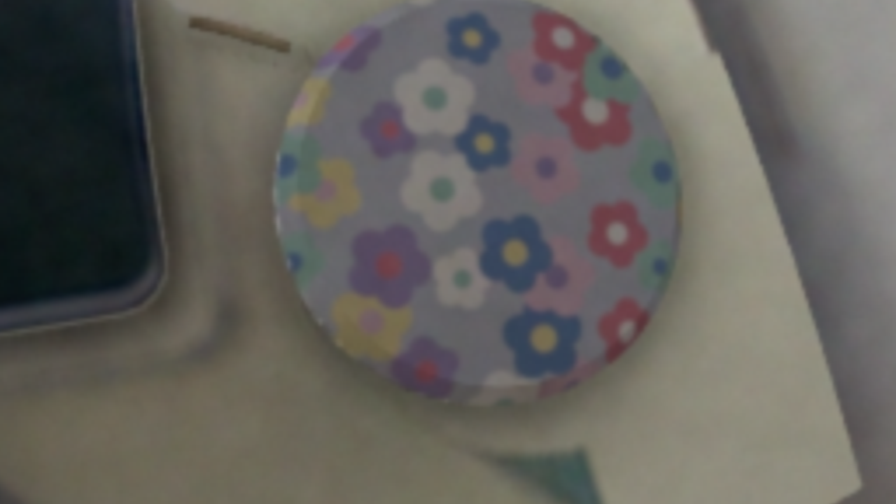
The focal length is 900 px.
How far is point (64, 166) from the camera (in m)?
0.174
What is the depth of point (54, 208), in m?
0.172
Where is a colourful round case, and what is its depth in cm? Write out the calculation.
Position in the image: (449, 201)
Opposite edges: (273, 197), (682, 197)
Apparent span = 682 - 273 = 409 px
True span ≈ 9.2 cm
Depth = focal length × true span / apparent span = 900 × 9.2 / 409 = 20.2 cm
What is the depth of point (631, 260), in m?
0.197
